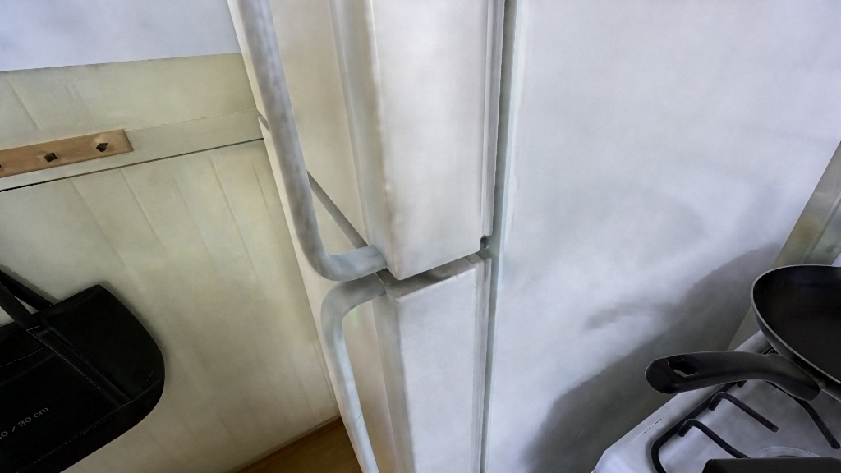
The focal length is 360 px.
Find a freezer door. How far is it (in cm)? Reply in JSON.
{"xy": [426, 98], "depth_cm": 19.8}
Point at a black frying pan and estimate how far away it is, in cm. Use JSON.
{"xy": [800, 337], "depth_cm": 44.3}
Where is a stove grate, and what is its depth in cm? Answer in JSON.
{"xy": [686, 425], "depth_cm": 37.5}
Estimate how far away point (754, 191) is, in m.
0.467
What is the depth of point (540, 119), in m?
0.243
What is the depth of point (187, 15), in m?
0.696
